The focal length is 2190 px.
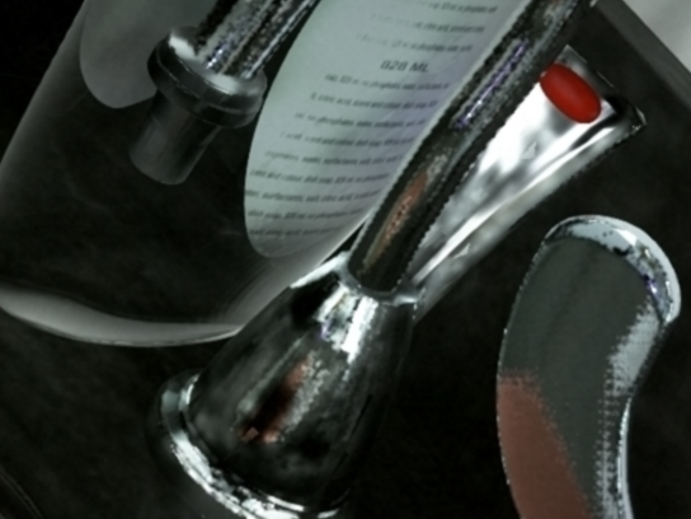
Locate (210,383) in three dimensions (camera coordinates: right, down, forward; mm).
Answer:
(-27, 25, 438)

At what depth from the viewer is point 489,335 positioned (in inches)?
19.31

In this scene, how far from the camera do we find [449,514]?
1.589 ft

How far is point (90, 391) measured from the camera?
0.446 m

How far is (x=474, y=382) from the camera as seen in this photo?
1.616ft

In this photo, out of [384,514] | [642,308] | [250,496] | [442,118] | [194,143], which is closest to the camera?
[194,143]

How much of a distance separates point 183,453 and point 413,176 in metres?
0.075

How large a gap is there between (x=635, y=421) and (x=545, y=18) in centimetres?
10.6

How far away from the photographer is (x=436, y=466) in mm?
498

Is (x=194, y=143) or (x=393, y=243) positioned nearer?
(x=194, y=143)

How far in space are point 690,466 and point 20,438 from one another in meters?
0.136

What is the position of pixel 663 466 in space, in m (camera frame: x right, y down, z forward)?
(0.066, 0.043, 0.454)

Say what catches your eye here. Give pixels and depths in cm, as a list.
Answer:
- small faucet [290,391]: 42.6 cm
- tap handle [548,375]: 36.4 cm

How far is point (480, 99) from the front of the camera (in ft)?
1.309

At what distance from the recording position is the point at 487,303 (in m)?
0.492

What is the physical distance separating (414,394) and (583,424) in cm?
14.5

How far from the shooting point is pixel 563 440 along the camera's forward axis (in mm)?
364

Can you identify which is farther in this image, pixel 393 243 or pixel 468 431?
pixel 468 431
